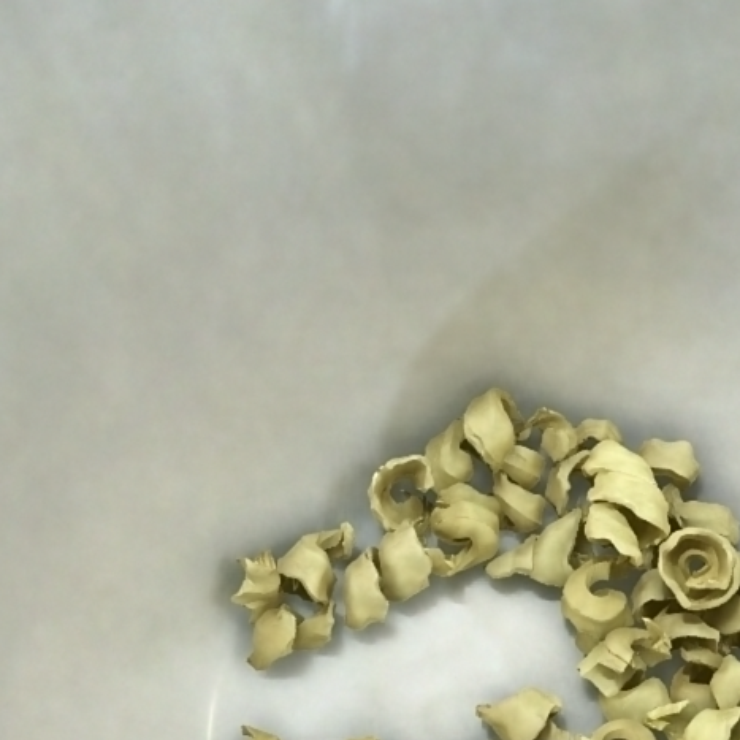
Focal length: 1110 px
Which object has the greater depth, the spot at (566,135) or the spot at (634,558)? Answer in a sentence.
=> Comparing the spot at (634,558) and the spot at (566,135), the more distant object is the spot at (634,558).
What is the direct line distance between the spot at (634,558) and the spot at (409,211)? Roughly is fine. Answer in a sentence.
=> The direct distance between the spot at (634,558) and the spot at (409,211) works out to 10 cm.
Which is the closer of the two, the spot at (653,420) or the spot at (19,526)? Answer in a sentence.
=> Between the spot at (653,420) and the spot at (19,526), the one more in the foreground is the spot at (19,526).
